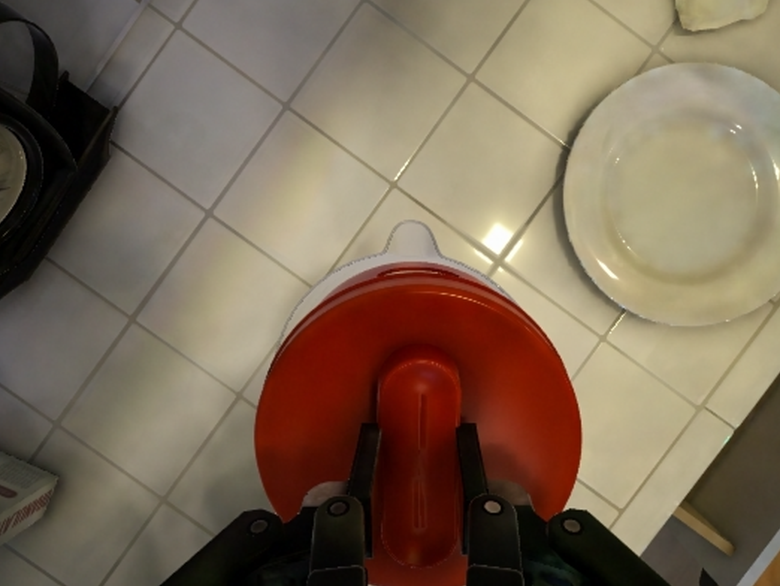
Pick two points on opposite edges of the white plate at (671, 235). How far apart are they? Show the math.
Real size ≈ 21.2 cm
Edge pixels: (692, 61), (692, 325)
Size in pixels = 325 − 61 = 264 px
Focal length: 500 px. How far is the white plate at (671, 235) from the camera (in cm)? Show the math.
Distance from the camera = focal length × real size / size in pixels = 500 × 21.2 / 264 = 40.2 cm
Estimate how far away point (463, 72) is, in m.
0.422
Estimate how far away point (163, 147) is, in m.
0.421
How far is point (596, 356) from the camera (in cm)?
43.0
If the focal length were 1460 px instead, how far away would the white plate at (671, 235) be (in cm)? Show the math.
Distance from the camera = focal length × real size / size in pixels = 1460 × 21.2 / 264 = 117.2 cm
